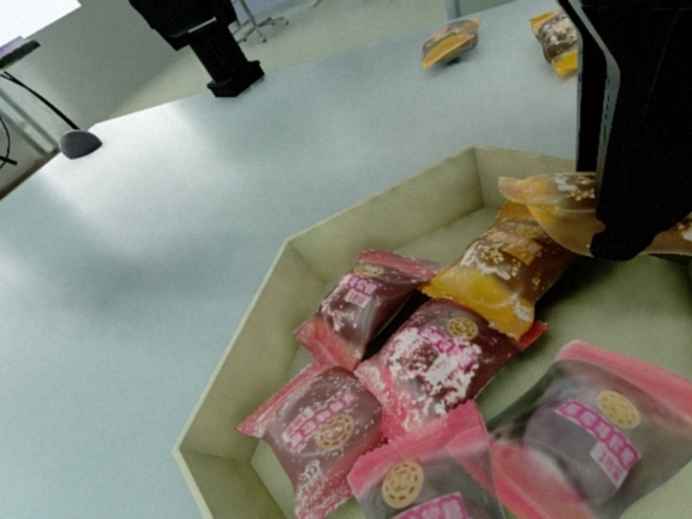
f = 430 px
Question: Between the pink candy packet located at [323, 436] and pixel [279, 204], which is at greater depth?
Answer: Pixel [279, 204] is farther.

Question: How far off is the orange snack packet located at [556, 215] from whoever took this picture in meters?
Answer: It's about 0.113 m away.

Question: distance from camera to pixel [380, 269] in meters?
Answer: It's about 0.199 m away.

